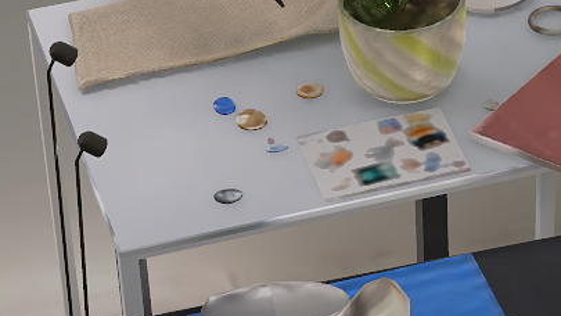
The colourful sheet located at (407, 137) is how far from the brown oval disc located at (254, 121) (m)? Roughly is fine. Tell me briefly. Just about 0.2 meters.
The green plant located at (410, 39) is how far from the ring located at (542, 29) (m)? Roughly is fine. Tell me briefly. Just about 0.3 meters.
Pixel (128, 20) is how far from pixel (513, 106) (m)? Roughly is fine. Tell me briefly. Just about 0.6 meters.
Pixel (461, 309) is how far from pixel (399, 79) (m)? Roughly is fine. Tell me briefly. Just about 0.4 meters.
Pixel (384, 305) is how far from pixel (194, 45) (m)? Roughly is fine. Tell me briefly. Just about 0.8 meters.
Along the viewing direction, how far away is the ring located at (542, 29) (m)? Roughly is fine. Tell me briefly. 4.4 meters or so.
